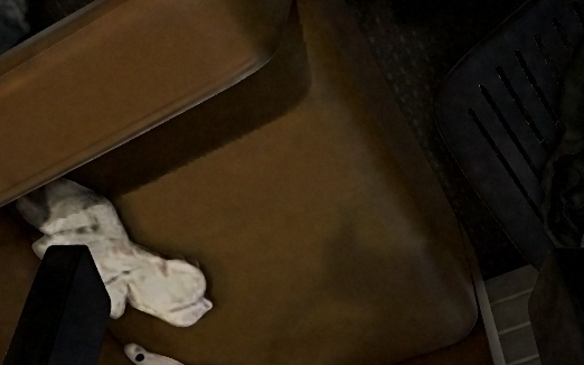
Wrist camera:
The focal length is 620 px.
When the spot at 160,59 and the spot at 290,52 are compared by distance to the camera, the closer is the spot at 160,59.
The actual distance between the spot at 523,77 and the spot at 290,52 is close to 27 cm.
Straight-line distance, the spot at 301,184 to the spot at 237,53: 35 cm.
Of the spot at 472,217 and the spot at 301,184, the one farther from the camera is the spot at 472,217.
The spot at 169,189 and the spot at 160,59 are 37 cm apart.
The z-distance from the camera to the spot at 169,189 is 85 cm.
